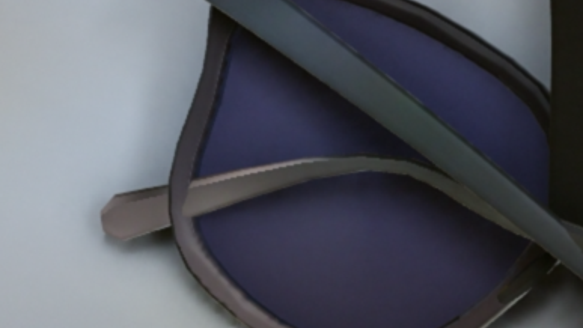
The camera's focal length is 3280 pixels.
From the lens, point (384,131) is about 52 centimetres away.
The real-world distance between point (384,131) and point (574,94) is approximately 4 centimetres.
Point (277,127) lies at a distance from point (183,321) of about 4 centimetres.
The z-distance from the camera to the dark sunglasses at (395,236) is 52 centimetres.
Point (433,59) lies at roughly 52 centimetres from the camera.
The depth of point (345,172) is 51 centimetres.
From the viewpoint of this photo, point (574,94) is 49 centimetres away.
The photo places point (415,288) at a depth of 52 centimetres.
